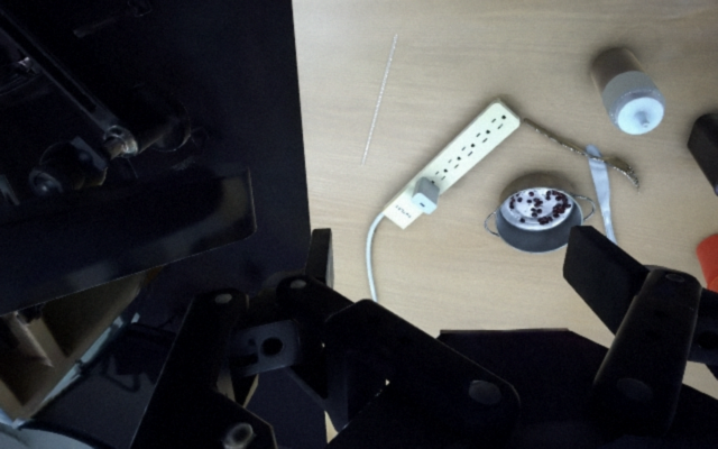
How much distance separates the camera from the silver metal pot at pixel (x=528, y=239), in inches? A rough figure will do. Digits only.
28
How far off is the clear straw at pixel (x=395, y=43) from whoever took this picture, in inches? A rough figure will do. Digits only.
23
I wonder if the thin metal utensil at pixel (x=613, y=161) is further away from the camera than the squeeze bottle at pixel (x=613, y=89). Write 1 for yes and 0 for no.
1
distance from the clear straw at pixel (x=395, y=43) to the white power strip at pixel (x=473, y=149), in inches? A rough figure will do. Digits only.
7
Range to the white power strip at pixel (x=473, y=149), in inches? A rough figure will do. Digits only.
25
